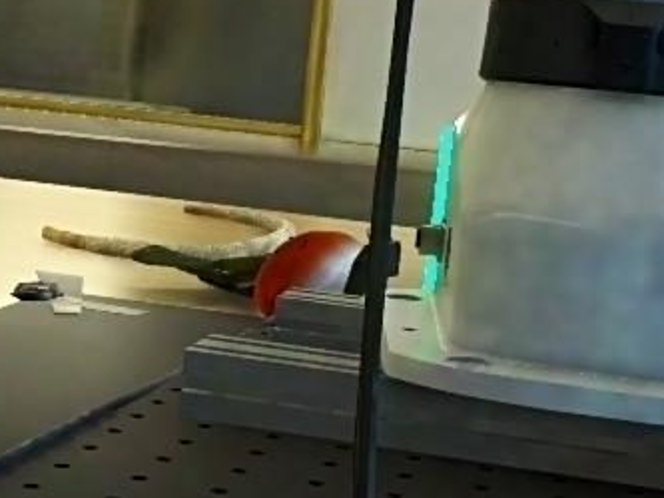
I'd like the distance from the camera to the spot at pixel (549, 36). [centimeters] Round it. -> 56 centimeters
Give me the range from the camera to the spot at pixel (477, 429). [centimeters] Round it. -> 52 centimeters
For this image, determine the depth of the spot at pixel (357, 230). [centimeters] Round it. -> 171 centimeters
